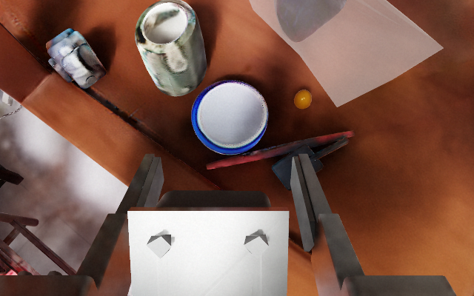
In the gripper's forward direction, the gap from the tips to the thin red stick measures 0.041 metres.
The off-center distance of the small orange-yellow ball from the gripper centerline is 0.044 metres right.
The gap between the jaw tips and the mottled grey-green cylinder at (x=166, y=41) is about 0.097 metres.
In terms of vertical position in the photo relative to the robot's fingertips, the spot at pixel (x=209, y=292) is further down.
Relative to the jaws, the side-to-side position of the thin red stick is 0.028 metres right.
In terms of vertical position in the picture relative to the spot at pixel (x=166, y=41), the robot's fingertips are further down.
